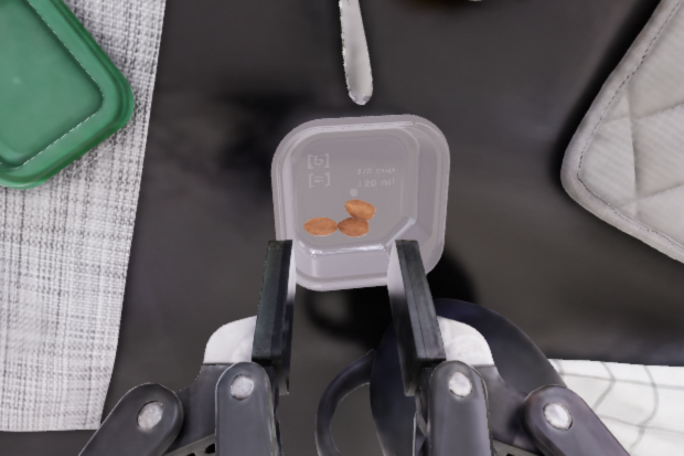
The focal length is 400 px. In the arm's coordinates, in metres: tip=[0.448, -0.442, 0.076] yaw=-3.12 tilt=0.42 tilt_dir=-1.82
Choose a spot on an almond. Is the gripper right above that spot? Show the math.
Almond: pixel (360, 228)
Going straight down, the gripper lands at: (312, 167)
Error right in the picture ~ 0.027 m
Error up in the picture ~ -0.036 m
Picture right, in the arm's axes = (cos(yaw), sin(yaw)) = (cos(-3.12), sin(-3.12)) = (-1.000, -0.022)
Picture up, in the arm's axes = (-sin(yaw), cos(yaw)) = (0.022, -1.000)
Move = error right * picture right + error up * picture up = 0.027 * (-1.000, -0.022) + (-0.036) * (0.022, -1.000) = (-0.028, 0.035) m
Goal = tip + move = (0.448, -0.442) + (-0.028, 0.035) = (0.420, -0.407) m
Distance to move = sqrt((-0.028)**2 + 0.035**2) = 0.045 m
Lined up (within 0.02 m)? 0.045 >= 0.02, so no
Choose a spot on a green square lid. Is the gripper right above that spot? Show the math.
Green square lid: pixel (24, 57)
Going straight down, the gripper lands at: (312, 167)
Error right in the picture ~ -0.136 m
Error up in the picture ~ 0.060 m
Picture right, in the arm's axes = (cos(yaw), sin(yaw)) = (cos(-3.12), sin(-3.12)) = (-1.000, -0.022)
Picture up, in the arm's axes = (-sin(yaw), cos(yaw)) = (0.022, -1.000)
Move = error right * picture right + error up * picture up = -0.136 * (-1.000, -0.022) + 0.060 * (0.022, -1.000) = (0.137, -0.057) m
Goal = tip + move = (0.448, -0.442) + (0.137, -0.057) = (0.585, -0.499) m
Distance to move = sqrt(0.137**2 + (-0.057)**2) = 0.148 m
Lined up (within 0.02 m)? 0.148 >= 0.02, so no
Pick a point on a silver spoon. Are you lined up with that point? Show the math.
Silver spoon: pixel (359, 82)
Going straight down, the gripper lands at: (312, 167)
Error right in the picture ~ 0.026 m
Error up in the picture ~ 0.046 m
Picture right, in the arm's axes = (cos(yaw), sin(yaw)) = (cos(-3.12), sin(-3.12)) = (-1.000, -0.022)
Picture up, in the arm's axes = (-sin(yaw), cos(yaw)) = (0.022, -1.000)
Move = error right * picture right + error up * picture up = 0.026 * (-1.000, -0.022) + 0.046 * (0.022, -1.000) = (-0.025, -0.047) m
Goal = tip + move = (0.448, -0.442) + (-0.025, -0.047) = (0.423, -0.489) m
Distance to move = sqrt((-0.025)**2 + (-0.047)**2) = 0.053 m
Lined up (within 0.02 m)? 0.053 >= 0.02, so no
